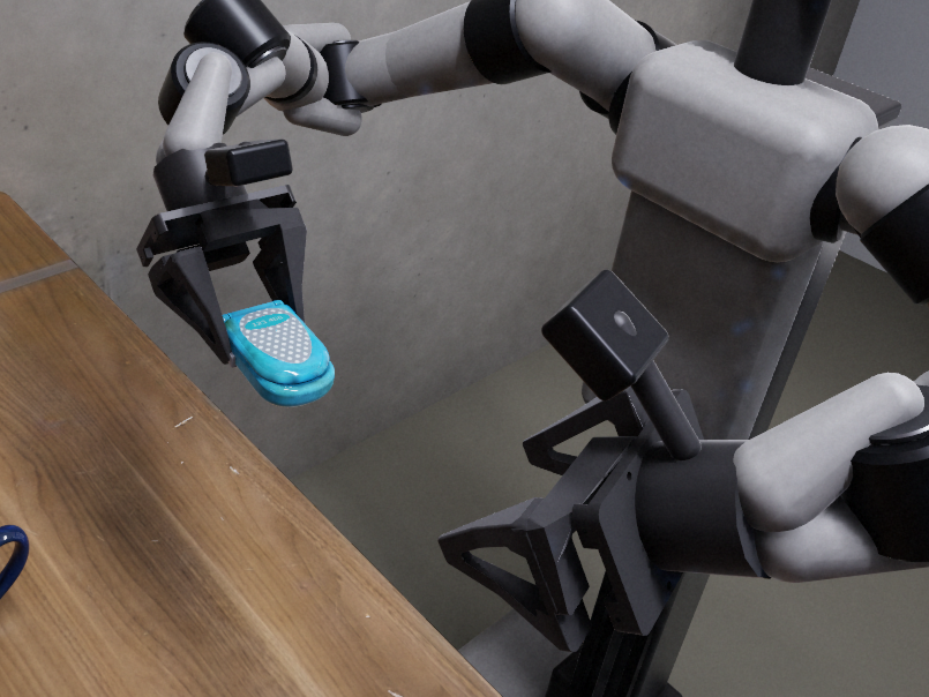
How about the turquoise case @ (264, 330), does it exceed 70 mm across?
no
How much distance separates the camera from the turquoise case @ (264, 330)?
646 mm
